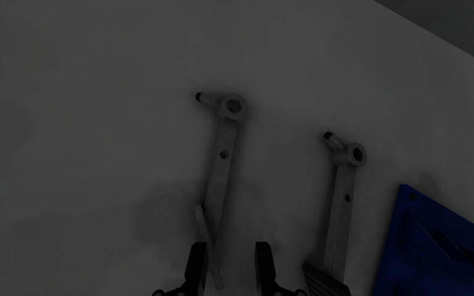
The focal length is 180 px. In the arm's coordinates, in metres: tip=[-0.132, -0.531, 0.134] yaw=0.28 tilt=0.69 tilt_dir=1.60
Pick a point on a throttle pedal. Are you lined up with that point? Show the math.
Throttle pedal: pixel (218, 181)
Spot straight below the gripper: (222, 227)
Offset right in the image ≈ -0.006 m
Offset up in the image ≈ 0.040 m
Image right, in the arm's axes = (cos(yaw), sin(yaw)) = (cos(0.28), sin(0.28)) = (0.961, 0.276)
Image up, in the arm's axes = (-sin(yaw), cos(yaw)) = (-0.276, 0.961)
Move = offset right × image right + offset up × image up = -0.006 × (0.961, 0.276) + 0.040 × (-0.276, 0.961) = (-0.017, 0.037) m
Target = tip + move = (-0.132, -0.531) + (-0.017, 0.037) = (-0.149, -0.494) m
Length of the move = √((-0.017)² + 0.037²) = 0.041 m
Lined up (within 0.02 m)? 0.041 ≥ 0.02, so no
